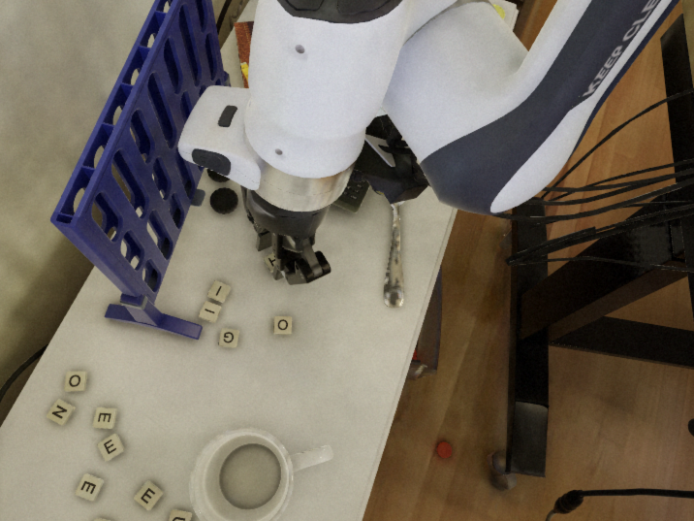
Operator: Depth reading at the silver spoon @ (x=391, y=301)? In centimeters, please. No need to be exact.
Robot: Roughly 58 cm
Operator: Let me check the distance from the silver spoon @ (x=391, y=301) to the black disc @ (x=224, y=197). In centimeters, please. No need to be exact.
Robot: Roughly 23 cm
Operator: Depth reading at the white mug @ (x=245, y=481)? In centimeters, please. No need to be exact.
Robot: Roughly 50 cm
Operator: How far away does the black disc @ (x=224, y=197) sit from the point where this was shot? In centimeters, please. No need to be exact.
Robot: Roughly 61 cm
